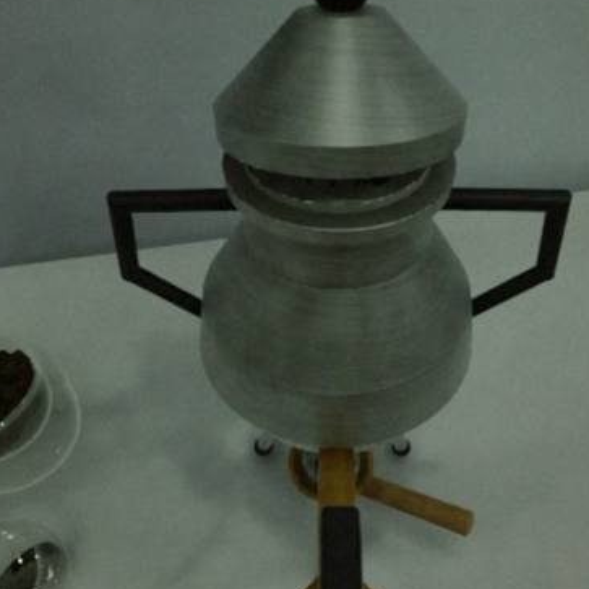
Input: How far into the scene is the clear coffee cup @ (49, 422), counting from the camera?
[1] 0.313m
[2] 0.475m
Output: 1
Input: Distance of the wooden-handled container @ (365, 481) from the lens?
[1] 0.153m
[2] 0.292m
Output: 2
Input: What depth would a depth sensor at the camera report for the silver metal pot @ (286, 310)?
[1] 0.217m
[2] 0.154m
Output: 2
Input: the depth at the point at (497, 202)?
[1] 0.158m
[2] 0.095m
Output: 1
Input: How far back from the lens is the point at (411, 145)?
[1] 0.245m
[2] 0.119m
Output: 2
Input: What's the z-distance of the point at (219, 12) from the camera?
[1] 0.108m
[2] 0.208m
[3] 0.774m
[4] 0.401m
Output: 4
